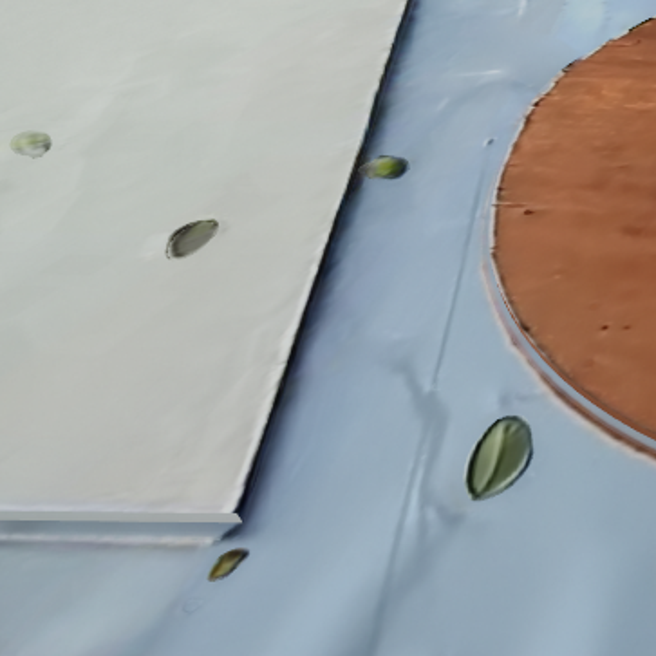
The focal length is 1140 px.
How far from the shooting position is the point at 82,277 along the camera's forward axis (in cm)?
85.8

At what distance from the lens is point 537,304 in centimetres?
71.5

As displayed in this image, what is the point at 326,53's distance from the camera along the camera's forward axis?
0.962m

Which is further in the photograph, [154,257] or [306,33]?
[306,33]

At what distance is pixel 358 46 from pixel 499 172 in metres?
0.214

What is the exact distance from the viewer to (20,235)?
2.997ft

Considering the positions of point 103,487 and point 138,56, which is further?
point 138,56

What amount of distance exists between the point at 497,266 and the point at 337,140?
0.647 ft

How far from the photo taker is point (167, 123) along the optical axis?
0.959 metres

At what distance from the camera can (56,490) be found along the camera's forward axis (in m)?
0.725

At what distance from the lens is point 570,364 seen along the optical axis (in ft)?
2.216

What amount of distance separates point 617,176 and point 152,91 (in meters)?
0.423

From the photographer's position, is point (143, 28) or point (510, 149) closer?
point (510, 149)

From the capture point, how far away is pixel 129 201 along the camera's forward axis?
0.903m

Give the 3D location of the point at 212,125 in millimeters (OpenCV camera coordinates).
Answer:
(-91, -162, 939)

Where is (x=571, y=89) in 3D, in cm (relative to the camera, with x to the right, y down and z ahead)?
(18.2, -17.8, 84.6)

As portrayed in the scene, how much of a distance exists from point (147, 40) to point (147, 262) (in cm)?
29.6

